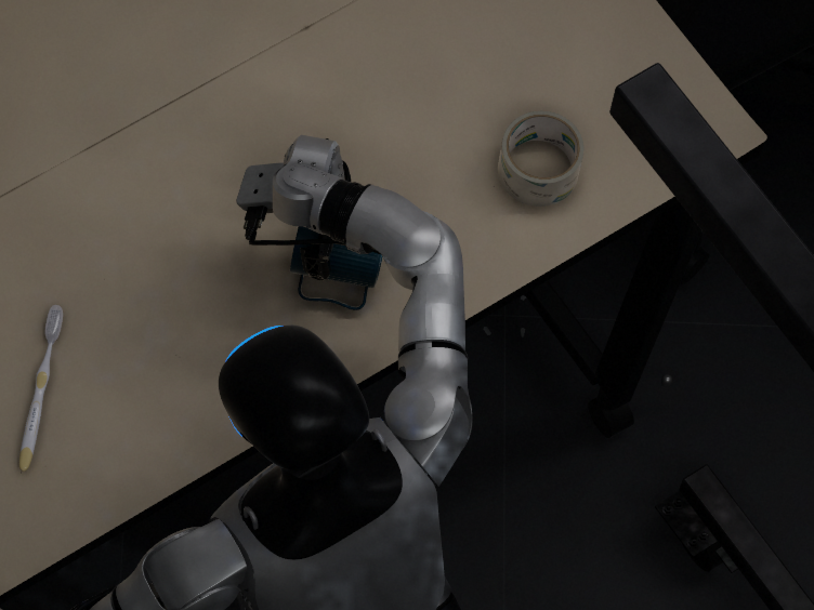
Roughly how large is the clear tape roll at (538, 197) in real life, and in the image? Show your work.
Actual size: about 10.4 cm
Edges: (532, 205), (549, 111)
Apparent size = sqrt((549 - 532)^2 + (205 - 111)^2) = 96 px
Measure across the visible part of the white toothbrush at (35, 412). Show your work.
Actual size: about 18.9 cm
Edges: (24, 471), (57, 305)
Apparent size = sqrt((57 - 24)^2 + (471 - 305)^2) = 169 px
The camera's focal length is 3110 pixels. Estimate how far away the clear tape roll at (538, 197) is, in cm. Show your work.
Depth = focal length * actual size / apparent size = 3110 * 10.4 / 96 = 336.9 cm
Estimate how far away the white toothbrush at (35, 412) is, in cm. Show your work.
Depth = focal length * actual size / apparent size = 3110 * 18.9 / 169 = 347.8 cm
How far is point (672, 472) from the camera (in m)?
4.13
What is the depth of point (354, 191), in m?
3.11
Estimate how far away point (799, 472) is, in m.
4.14
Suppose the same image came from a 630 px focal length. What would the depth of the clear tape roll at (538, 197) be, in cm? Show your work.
Depth = focal length * actual size / apparent size = 630 * 10.4 / 96 = 68.2 cm
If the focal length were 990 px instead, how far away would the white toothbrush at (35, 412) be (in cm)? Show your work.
Depth = focal length * actual size / apparent size = 990 * 18.9 / 169 = 110.7 cm
